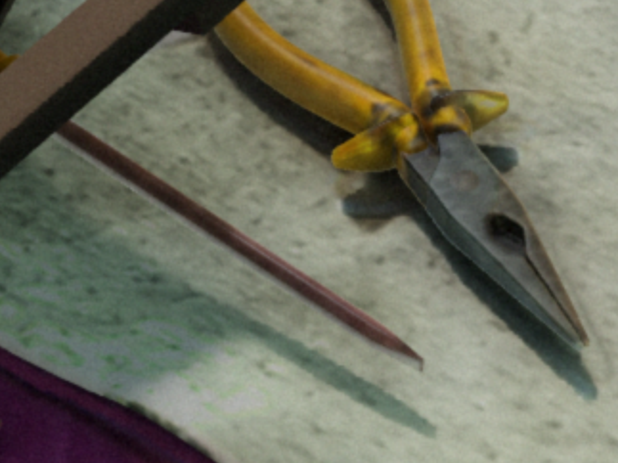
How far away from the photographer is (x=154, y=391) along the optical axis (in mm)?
1041

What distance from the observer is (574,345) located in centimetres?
104.4

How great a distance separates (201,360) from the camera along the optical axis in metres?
1.05

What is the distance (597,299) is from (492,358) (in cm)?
3.1

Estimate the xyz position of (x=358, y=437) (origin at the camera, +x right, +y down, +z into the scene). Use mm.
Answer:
(11, 47, 1038)

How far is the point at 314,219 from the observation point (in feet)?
3.56

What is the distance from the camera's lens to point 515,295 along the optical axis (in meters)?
1.06

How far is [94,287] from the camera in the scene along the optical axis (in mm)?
1069

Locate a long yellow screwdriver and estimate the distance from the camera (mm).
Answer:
(81, 142), 1072 mm

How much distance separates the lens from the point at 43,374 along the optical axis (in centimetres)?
105.4

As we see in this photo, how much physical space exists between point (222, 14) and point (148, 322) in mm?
110

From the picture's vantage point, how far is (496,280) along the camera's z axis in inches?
41.84

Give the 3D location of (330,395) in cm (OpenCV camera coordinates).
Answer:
(0.5, 3.8, 104.7)

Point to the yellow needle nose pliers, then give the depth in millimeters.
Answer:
(379, 125), 1082 millimeters
